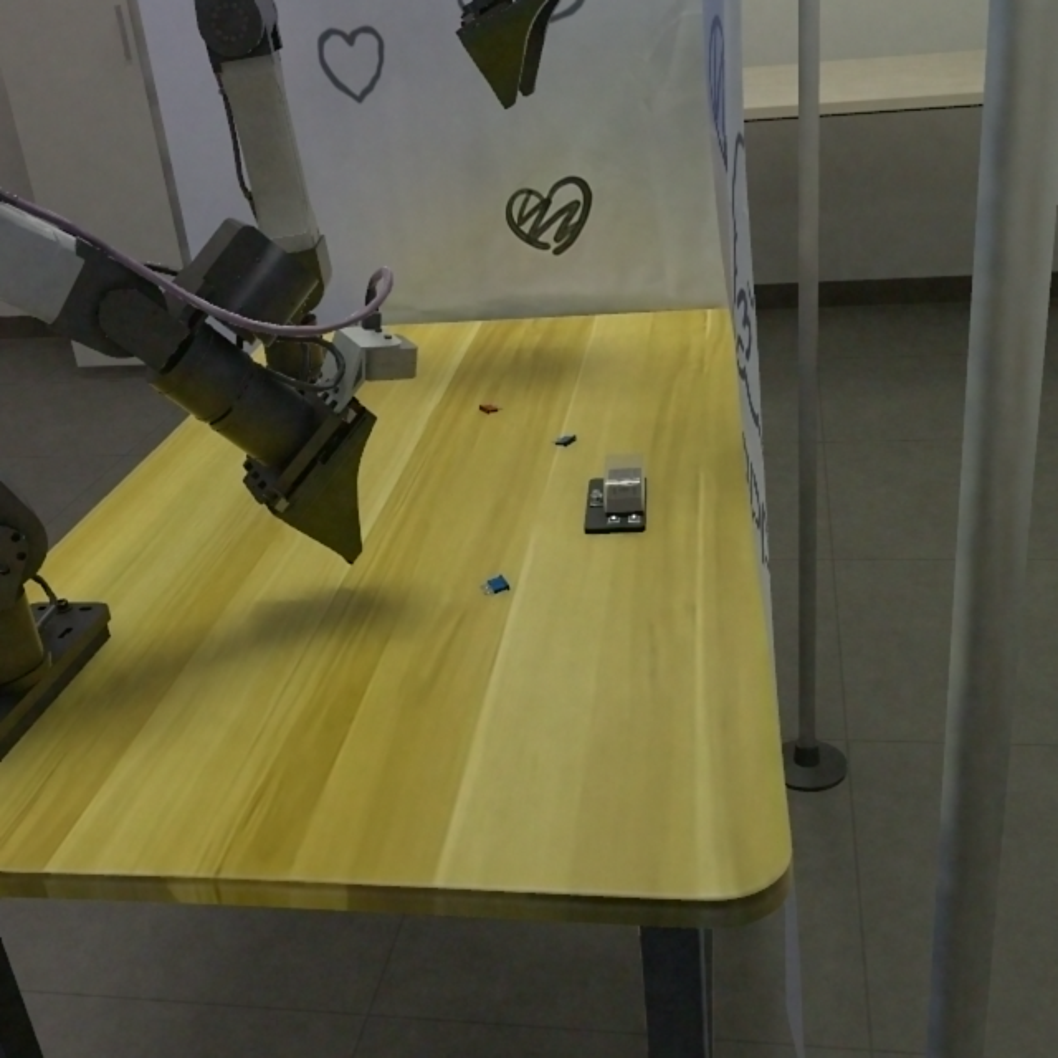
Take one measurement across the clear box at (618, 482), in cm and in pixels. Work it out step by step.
Actual size ≈ 3.3 cm
Opposite edges: (603, 482), (644, 482)
Apparent size = 644 - 603 = 41 px
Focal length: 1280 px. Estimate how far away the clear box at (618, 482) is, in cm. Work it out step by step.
Depth = focal length * actual size / apparent size = 1280 * 3.3 / 41 = 103.0 cm
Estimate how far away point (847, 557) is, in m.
2.521
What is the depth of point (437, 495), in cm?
115.0
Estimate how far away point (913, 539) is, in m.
2.564
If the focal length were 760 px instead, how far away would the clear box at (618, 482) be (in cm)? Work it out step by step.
Depth = focal length * actual size / apparent size = 760 * 3.3 / 41 = 61.2 cm
